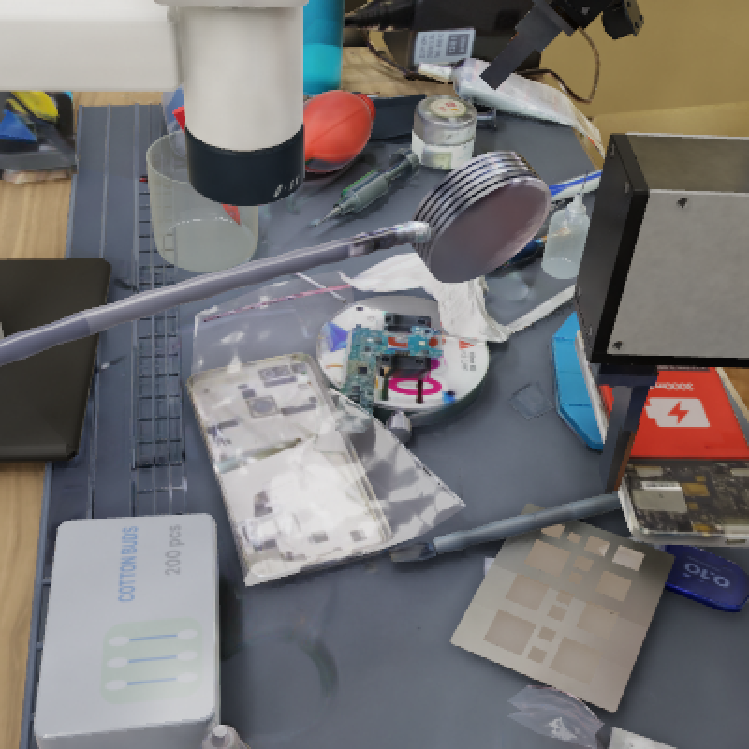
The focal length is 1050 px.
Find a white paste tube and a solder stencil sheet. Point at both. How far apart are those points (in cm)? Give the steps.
White paste tube: pixel (512, 96), depth ≈ 89.4 cm
Solder stencil sheet: pixel (588, 568), depth ≈ 53.7 cm
Difference in the image plane ≈ 33.6 cm
Depth difference = 89.4 − 53.7 = 35.7 cm
Distance = √(difference in the image plane² + depth difference²) = √(33.6² + 35.7²) = 49.0 cm
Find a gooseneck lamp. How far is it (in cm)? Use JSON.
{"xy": [500, 208], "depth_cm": 45.9}
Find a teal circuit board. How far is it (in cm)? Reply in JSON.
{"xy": [364, 356], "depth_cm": 62.5}
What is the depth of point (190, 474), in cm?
57.6
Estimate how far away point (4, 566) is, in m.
0.53
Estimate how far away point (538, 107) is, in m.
0.89
